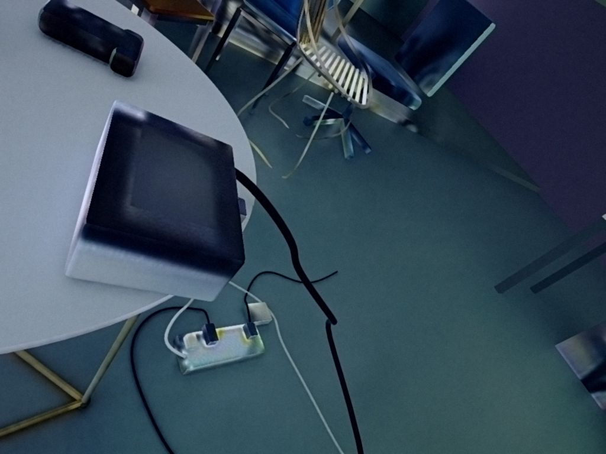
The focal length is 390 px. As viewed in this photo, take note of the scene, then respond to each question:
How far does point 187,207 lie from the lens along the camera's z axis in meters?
0.246

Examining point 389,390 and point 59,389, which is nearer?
point 59,389

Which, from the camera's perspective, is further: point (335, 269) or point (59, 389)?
point (335, 269)

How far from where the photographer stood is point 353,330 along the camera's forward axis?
4.650 feet

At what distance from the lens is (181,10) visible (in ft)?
4.271

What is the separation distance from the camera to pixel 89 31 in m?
0.366

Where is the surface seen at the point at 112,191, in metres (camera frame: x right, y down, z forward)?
(-0.108, -0.020, 0.219)

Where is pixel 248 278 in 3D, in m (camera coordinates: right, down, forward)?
(-0.181, 0.169, 1.277)

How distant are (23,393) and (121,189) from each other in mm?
748

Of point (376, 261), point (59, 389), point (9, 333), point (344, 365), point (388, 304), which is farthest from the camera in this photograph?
point (376, 261)

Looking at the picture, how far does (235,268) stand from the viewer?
0.247 metres

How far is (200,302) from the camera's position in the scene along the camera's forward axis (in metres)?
1.103

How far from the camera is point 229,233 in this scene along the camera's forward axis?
25.3 centimetres

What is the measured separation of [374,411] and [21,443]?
3.042 feet

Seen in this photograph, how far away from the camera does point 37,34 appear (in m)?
0.359

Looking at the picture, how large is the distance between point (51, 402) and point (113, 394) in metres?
0.114

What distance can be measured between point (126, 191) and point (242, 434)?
87.9 cm
